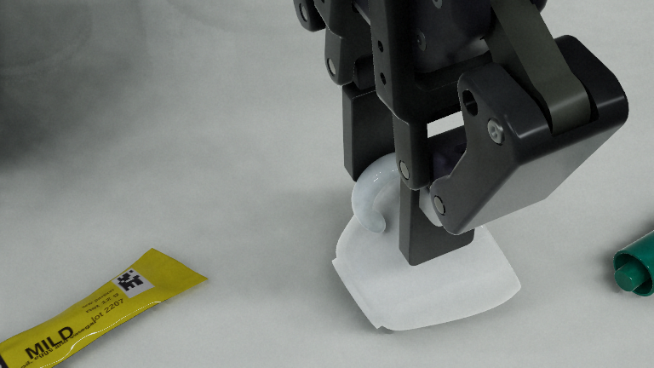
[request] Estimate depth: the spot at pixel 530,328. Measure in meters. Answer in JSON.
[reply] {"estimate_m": 0.373}
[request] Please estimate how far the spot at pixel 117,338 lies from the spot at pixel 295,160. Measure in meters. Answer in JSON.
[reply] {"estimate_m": 0.104}
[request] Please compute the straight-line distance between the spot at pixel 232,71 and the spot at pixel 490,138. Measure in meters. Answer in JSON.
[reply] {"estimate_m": 0.262}
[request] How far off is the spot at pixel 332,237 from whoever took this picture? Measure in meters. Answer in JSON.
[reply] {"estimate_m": 0.403}
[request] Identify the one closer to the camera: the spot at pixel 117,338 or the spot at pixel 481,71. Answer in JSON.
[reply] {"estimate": "spot at pixel 481,71"}
